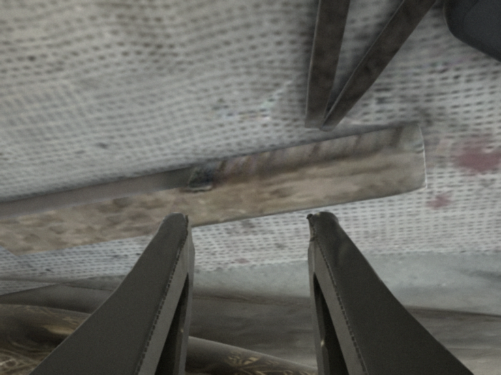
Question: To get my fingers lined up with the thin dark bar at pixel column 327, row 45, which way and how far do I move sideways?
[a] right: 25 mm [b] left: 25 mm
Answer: [a]

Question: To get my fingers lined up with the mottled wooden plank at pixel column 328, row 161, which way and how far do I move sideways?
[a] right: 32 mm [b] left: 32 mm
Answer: [a]

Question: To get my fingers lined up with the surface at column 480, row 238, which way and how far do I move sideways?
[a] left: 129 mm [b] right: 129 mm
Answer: [b]

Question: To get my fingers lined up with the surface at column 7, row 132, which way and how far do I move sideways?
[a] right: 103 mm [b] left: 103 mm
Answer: [b]

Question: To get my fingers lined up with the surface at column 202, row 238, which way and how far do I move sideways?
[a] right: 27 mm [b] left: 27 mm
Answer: [b]

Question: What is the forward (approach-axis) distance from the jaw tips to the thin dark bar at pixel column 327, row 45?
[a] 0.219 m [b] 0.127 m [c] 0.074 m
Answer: [c]

